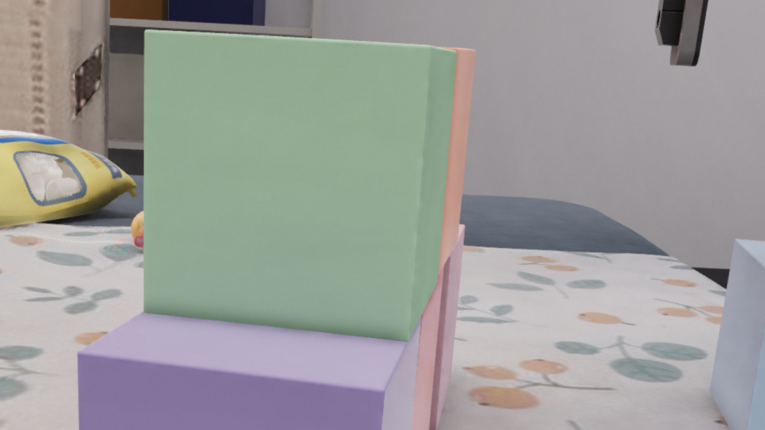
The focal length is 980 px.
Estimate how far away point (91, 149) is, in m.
1.08
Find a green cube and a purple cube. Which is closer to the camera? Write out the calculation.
Green cube: at (278, 226), depth ~ 24.0 cm
Purple cube: at (216, 422), depth ~ 21.7 cm
Comparison: 21.7 < 24.0
Closer to the camera: purple cube
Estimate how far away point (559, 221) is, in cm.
89.0
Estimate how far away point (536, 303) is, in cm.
58.2
